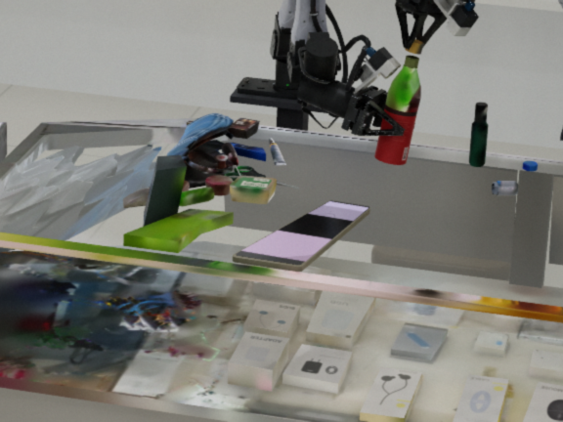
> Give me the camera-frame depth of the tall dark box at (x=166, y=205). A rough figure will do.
That's 3.2 metres.
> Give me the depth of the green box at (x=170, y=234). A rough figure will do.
That's 3.2 metres.
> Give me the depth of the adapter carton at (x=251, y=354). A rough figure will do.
That's 3.3 metres.
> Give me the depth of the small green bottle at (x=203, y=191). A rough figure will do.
That's 3.3 metres.
